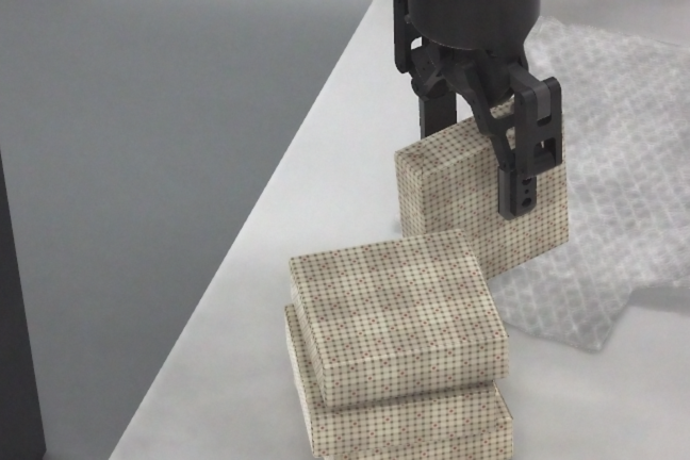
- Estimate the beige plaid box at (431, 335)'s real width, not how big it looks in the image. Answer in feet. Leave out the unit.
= 0.4
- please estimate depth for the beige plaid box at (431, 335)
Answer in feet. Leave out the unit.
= 5.1
